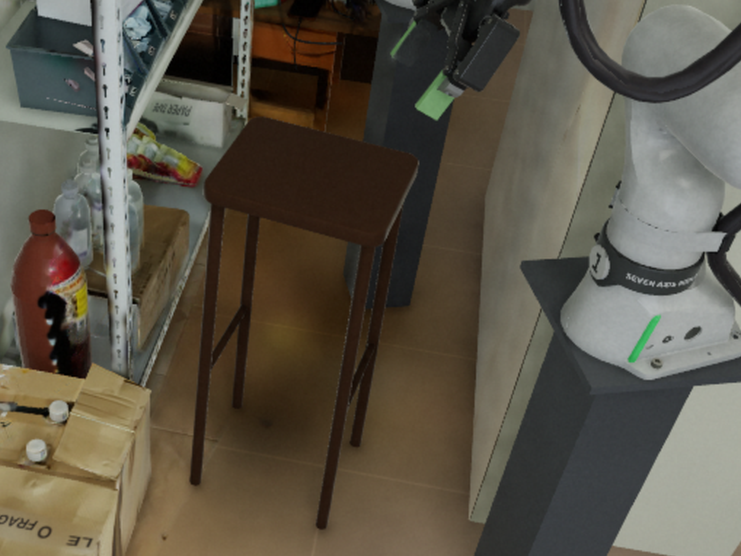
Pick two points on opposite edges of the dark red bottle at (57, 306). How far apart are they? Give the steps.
Actual size ≈ 14.3 cm
Edge pixels: (13, 310), (88, 304)
Apparent size = √((88 − 13)² + (310 − 304)²) = 75 px
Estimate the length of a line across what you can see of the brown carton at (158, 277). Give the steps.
Actual size ≈ 30.7 cm
Edge pixels: (149, 334), (170, 208)
Apparent size = √((170 − 149)² + (334 − 208)²) = 128 px
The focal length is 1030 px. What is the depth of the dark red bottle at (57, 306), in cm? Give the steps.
Distance from the camera = focal length × actual size / apparent size = 1030 × 14.3 / 75 = 196.4 cm
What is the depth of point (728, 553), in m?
1.98
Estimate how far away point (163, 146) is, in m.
2.73
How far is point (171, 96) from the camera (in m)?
2.79
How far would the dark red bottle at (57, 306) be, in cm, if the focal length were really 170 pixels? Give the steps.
Distance from the camera = focal length × actual size / apparent size = 170 × 14.3 / 75 = 32.4 cm
